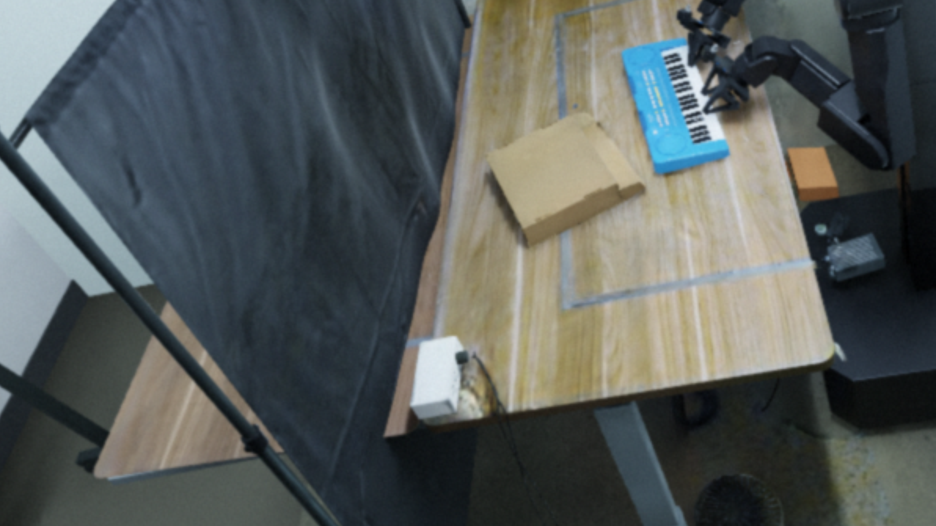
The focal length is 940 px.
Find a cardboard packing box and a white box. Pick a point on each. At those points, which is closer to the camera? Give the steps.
Cardboard packing box: pixel (553, 179), depth ≈ 196.4 cm
White box: pixel (432, 388), depth ≈ 164.7 cm
Depths: 164.7 < 196.4
Closer to the camera: white box
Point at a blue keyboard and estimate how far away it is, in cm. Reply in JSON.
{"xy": [674, 99], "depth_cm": 209.2}
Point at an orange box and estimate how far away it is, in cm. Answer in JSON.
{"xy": [823, 187], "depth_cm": 295.4}
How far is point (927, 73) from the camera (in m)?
1.910
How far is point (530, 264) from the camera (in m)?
1.881
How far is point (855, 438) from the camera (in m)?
2.356
